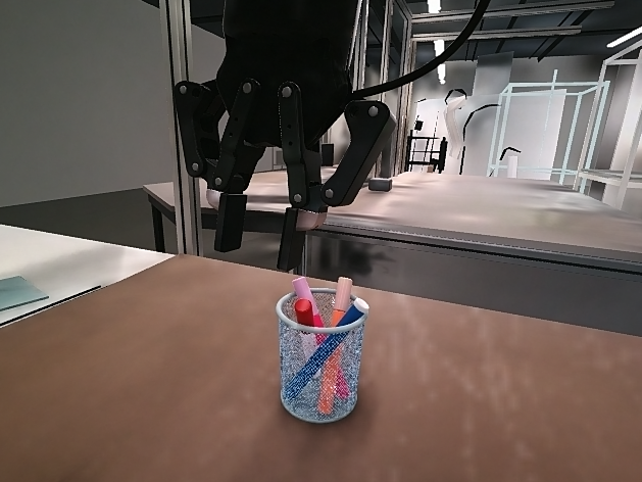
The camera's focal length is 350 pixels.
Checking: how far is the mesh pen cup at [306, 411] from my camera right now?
35.1 centimeters
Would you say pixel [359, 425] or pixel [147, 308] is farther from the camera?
pixel [147, 308]
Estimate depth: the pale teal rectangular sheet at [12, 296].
56.4 centimeters
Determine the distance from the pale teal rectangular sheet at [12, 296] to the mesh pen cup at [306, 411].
53.9 centimeters
